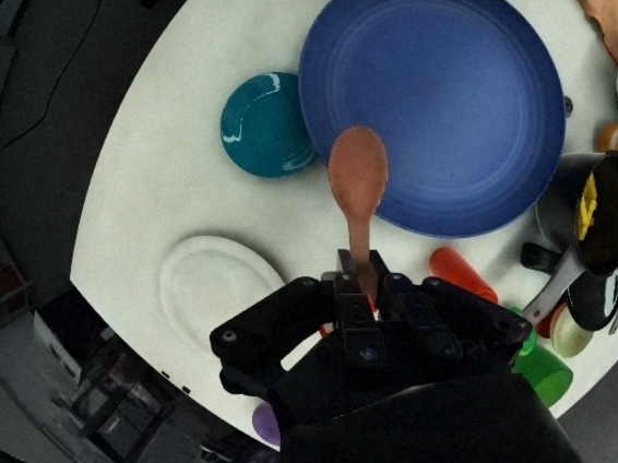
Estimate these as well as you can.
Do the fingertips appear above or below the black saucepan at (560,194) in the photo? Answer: below
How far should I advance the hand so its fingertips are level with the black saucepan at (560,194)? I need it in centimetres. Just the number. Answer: 1.2
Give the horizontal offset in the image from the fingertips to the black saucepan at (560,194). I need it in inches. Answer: 7.4 to the right
